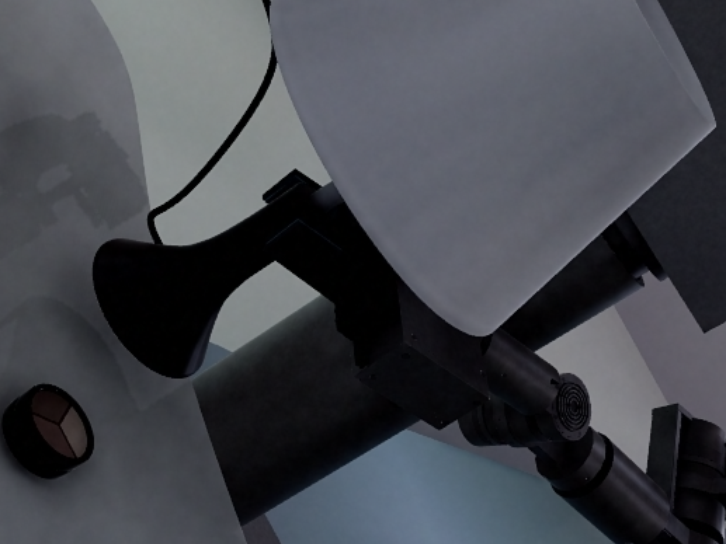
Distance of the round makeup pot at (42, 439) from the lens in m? The estimated depth of the round makeup pot at (42, 439) from the camera is 0.600 m.
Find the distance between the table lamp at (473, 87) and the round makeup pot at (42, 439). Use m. The estimated distance from the round makeup pot at (42, 439) to the table lamp at (473, 87) is 0.288 m.
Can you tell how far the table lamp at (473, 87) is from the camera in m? The table lamp at (473, 87) is at a depth of 0.559 m.
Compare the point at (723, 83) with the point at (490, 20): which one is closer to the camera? The point at (723, 83) and the point at (490, 20) differ in depth, and the closer of them is the point at (490, 20).
